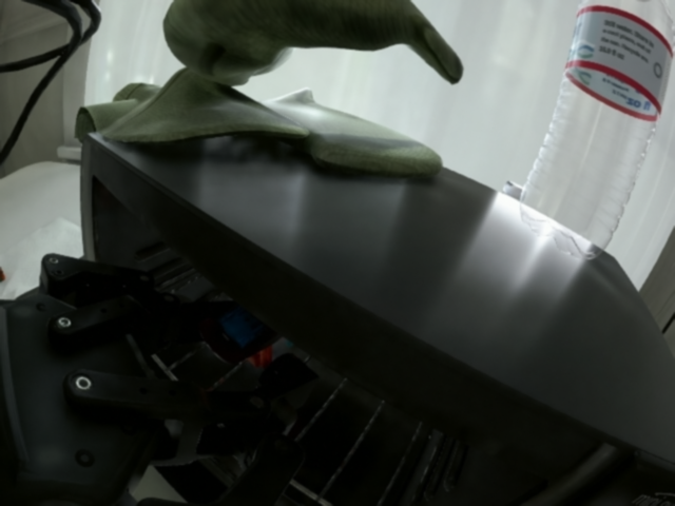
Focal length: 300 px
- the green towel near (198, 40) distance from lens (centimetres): 7.4
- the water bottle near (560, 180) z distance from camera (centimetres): 11.6
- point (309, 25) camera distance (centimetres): 8.6
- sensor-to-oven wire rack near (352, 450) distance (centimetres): 13.5
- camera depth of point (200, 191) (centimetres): 9.0
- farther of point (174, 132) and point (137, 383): point (174, 132)
